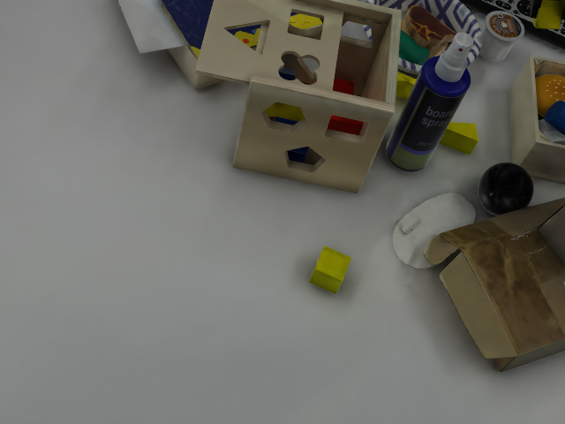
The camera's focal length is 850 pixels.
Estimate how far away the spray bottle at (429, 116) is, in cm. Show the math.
True size ≈ 5.0 cm
Opposite edges: (404, 105), (448, 125)
Apparent size = sqrt((448 - 404)^2 + (125 - 105)^2) = 48 px
Depth = focal length * true size / apparent size = 850 * 5.0 / 48 = 88.5 cm
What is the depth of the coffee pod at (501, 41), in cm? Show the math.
True size ≈ 6.1 cm
Opposite edges: (497, 61), (507, 12)
Apparent size = sqrt((507 - 497)^2 + (61 - 12)^2) = 50 px
Depth = focal length * true size / apparent size = 850 * 6.1 / 50 = 103.7 cm
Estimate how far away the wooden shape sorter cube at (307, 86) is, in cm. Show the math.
True size ≈ 13.9 cm
Opposite edges: (251, 75), (395, 105)
Apparent size = sqrt((395 - 251)^2 + (105 - 75)^2) = 147 px
Depth = focal length * true size / apparent size = 850 * 13.9 / 147 = 80.4 cm
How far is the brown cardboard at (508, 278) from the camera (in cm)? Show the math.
True size ≈ 15.5 cm
Opposite edges: (491, 217), (532, 361)
Apparent size = sqrt((532 - 491)^2 + (361 - 217)^2) = 150 px
Depth = focal length * true size / apparent size = 850 * 15.5 / 150 = 87.8 cm
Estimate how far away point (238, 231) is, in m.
0.87
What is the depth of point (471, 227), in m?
0.88
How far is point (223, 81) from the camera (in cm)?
97.6
